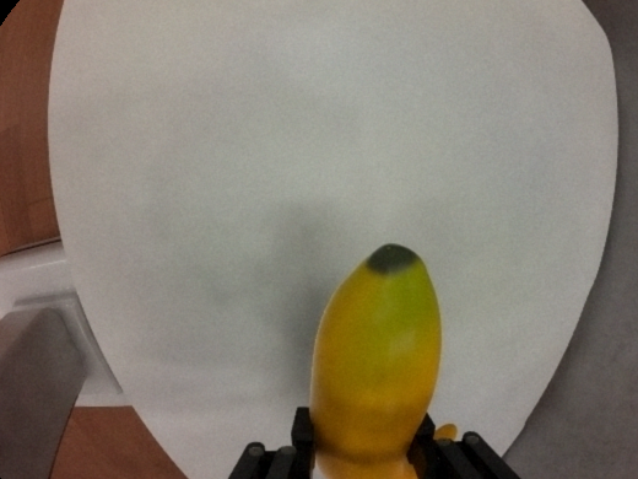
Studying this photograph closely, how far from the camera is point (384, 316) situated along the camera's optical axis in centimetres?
6.1

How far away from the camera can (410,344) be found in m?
0.06

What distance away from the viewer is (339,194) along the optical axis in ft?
0.39

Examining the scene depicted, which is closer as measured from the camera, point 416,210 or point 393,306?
point 393,306

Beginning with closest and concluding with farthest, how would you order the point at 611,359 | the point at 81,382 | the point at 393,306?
the point at 393,306
the point at 611,359
the point at 81,382

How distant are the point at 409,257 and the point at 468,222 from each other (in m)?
0.11

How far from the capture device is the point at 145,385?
4.42 inches

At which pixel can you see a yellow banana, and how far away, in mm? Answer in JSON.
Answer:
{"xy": [357, 403], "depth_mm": 63}

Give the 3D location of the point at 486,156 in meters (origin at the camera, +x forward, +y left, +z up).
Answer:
(0.138, -0.099, 0.050)

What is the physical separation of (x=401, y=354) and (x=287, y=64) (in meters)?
0.11

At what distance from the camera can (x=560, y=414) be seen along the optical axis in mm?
330

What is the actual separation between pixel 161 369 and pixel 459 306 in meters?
0.18

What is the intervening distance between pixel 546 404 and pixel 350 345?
2.129 ft

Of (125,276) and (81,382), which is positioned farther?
(81,382)

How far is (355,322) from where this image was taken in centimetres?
6.3

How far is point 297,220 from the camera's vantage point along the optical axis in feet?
0.38

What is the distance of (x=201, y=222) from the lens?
103 mm

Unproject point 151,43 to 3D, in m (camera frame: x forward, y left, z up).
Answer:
(0.075, 0.066, 0.077)
